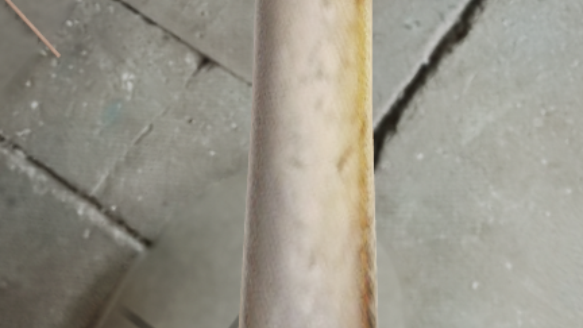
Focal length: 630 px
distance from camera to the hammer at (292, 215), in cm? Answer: 10.9cm
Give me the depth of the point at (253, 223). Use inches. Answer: 4.5in
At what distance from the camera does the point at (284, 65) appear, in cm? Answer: 11.8cm
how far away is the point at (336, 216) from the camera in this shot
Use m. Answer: 0.109m
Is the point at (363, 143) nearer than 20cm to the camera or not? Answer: Yep
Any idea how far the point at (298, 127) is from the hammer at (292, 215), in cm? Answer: 1.6cm
